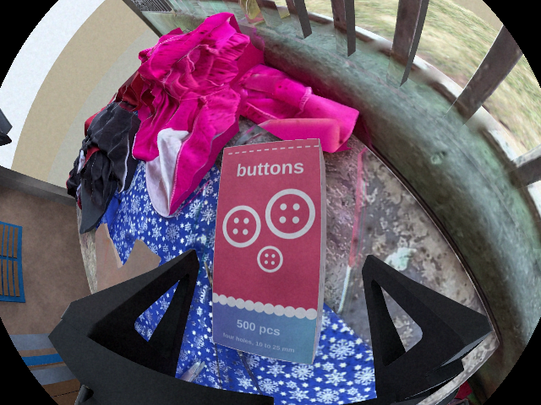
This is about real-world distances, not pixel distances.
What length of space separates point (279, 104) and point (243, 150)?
9.9cm

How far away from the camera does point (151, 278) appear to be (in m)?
0.069

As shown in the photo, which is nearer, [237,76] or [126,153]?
[237,76]

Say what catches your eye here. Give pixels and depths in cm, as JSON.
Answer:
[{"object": "black garment", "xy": [101, 149], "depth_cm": 30.3}, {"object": "bright pink garment", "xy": [179, 141], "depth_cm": 24.8}]

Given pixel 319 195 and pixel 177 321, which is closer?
pixel 177 321

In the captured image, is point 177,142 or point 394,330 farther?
point 177,142

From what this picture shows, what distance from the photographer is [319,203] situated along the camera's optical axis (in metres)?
0.144

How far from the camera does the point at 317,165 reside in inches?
5.96

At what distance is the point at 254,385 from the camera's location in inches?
6.70

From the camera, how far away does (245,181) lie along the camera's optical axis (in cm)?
16.8

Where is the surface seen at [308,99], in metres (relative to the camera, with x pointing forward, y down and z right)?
(0.200, -0.114, 0.041)

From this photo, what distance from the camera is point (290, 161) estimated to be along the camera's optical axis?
159mm

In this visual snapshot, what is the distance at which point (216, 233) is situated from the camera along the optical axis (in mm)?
166

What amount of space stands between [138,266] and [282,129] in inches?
11.52

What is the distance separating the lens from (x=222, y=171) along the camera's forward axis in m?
0.178

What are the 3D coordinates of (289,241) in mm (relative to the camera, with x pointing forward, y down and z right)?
(145, 29, 14)

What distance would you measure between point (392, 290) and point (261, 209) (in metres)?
0.110

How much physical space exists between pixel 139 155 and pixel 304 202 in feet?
1.010
